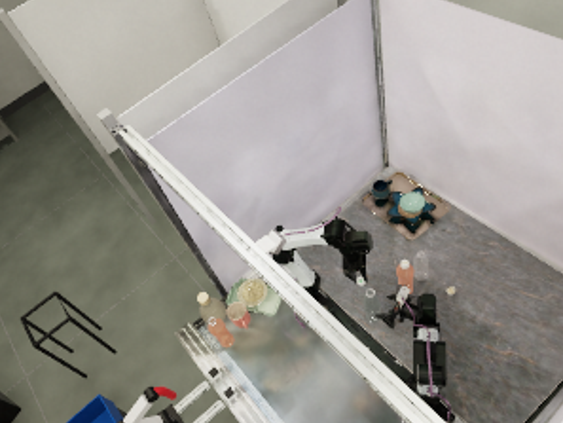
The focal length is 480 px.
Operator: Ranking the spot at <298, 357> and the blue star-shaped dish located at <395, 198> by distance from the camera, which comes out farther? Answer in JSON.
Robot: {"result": "blue star-shaped dish located at <395, 198>"}
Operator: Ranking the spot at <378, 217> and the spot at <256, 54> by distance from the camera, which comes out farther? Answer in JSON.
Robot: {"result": "spot at <378, 217>"}
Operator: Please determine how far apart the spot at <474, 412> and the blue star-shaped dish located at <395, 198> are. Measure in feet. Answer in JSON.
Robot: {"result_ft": 3.2}
